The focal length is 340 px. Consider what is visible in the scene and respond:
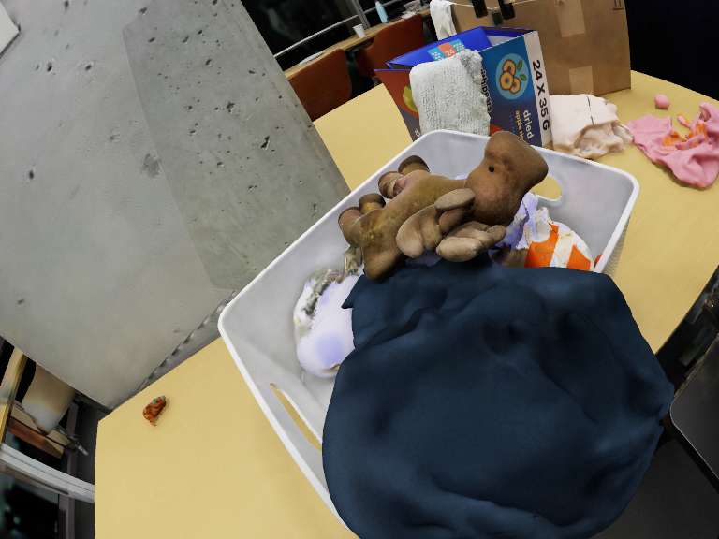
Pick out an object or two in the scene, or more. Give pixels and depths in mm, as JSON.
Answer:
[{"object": "brown plush animal", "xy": [477, 224], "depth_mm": 242}, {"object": "crumpled plastic bag", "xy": [306, 316], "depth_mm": 406}, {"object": "light grey cloth", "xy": [437, 91], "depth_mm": 424}, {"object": "pale pink cloth", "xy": [605, 133], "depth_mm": 476}]

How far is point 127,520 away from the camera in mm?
387

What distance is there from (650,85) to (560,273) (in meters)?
0.853

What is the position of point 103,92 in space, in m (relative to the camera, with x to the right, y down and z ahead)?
(-0.339, -0.235, 0.316)

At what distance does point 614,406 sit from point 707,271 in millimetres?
326

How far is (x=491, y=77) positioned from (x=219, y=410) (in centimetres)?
68.9

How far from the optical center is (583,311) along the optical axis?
0.629 feet

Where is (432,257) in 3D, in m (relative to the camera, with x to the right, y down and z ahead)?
(0.069, -0.011, 0.316)

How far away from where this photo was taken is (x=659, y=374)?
0.539 feet

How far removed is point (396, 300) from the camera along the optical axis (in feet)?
0.941

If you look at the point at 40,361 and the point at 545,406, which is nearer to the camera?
the point at 545,406

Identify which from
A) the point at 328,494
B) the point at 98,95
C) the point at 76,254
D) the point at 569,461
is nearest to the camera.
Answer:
the point at 569,461

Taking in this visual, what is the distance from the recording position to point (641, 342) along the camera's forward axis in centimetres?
19.2

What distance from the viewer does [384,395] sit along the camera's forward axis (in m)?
0.199

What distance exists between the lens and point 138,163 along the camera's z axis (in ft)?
1.286

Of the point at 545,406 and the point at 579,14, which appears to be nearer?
the point at 545,406

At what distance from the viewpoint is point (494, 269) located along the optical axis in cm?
23.9

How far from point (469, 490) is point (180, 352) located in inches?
24.10
